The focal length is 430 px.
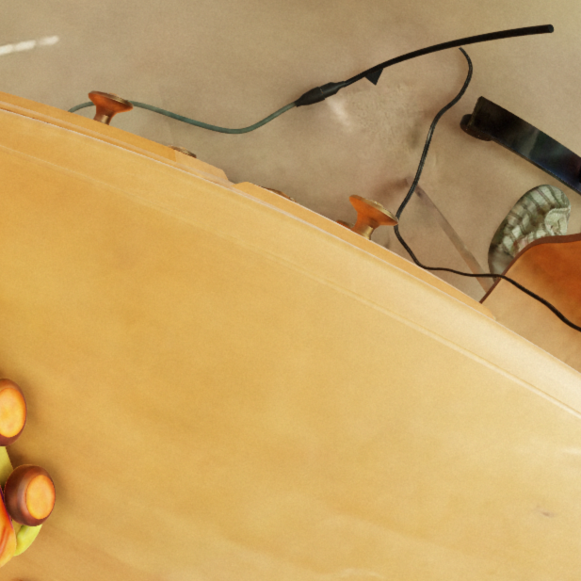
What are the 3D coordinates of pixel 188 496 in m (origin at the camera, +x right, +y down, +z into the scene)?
(-0.045, 0.087, 0.164)

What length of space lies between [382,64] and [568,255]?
53.4 cm

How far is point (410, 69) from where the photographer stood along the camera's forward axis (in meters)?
0.79

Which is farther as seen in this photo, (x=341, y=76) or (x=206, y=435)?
(x=341, y=76)

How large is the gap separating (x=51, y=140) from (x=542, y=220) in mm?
876

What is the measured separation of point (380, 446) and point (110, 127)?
19.5 centimetres

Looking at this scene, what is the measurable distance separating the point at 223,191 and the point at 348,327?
0.07 m

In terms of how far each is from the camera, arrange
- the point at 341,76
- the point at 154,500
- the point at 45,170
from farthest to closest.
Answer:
the point at 341,76
the point at 154,500
the point at 45,170

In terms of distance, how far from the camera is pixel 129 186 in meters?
0.15

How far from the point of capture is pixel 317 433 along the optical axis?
0.508 ft

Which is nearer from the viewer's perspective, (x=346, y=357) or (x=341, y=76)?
(x=346, y=357)

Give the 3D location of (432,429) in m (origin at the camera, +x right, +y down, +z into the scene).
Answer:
(0.055, 0.053, 0.151)

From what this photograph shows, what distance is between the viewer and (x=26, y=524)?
0.471 feet

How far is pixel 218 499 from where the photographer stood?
16.4 cm

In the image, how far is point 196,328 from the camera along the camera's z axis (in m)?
0.15

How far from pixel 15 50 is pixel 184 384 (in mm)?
1156

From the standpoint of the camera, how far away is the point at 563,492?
0.15m

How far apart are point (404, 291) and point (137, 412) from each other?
0.11 meters

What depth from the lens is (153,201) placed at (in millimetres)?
147

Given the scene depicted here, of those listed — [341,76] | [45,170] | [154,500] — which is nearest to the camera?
[45,170]

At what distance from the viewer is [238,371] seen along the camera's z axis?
0.15m

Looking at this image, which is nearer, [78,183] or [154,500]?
[78,183]

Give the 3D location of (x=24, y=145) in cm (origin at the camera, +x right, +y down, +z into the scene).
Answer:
(-10.8, -6.3, 14.6)
